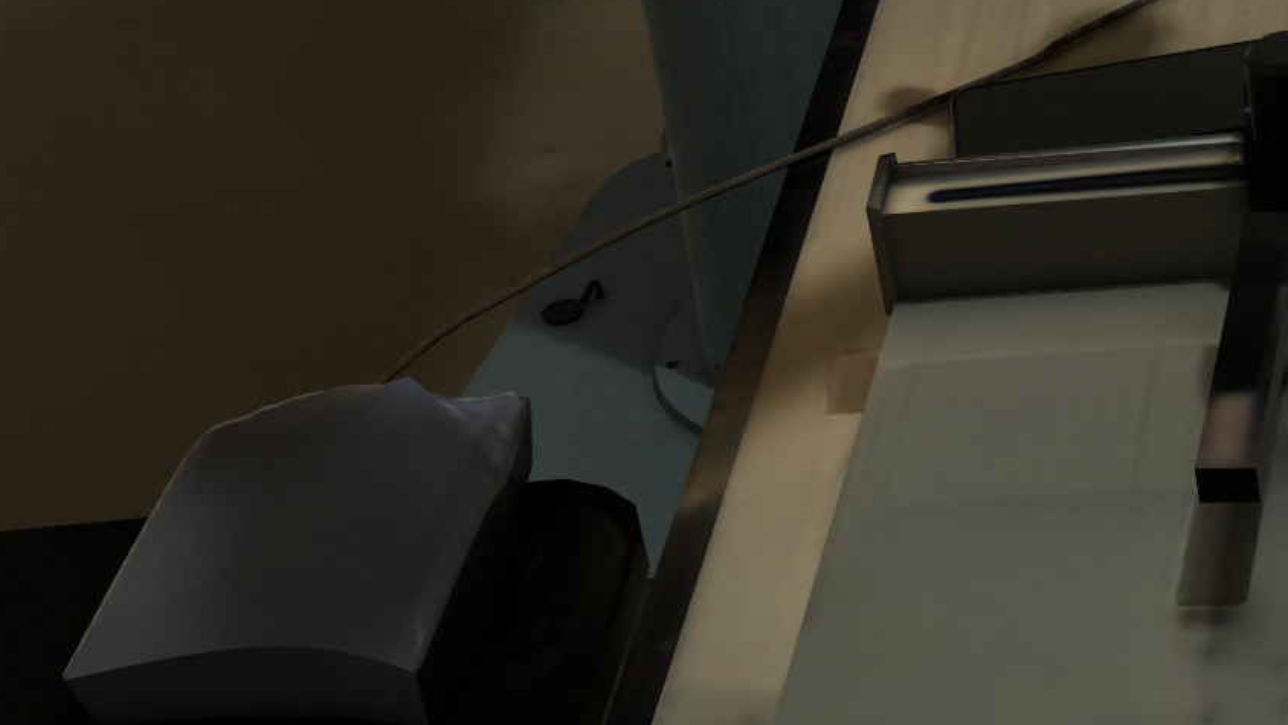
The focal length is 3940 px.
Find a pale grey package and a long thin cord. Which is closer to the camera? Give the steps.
Pale grey package: at (351, 504), depth ≈ 164.4 cm
Long thin cord: at (533, 278), depth ≈ 191.9 cm
Depths: 164.4 < 191.9
Closer to the camera: pale grey package
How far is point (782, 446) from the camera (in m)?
1.739
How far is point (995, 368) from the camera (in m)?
1.658
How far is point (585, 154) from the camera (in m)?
3.485
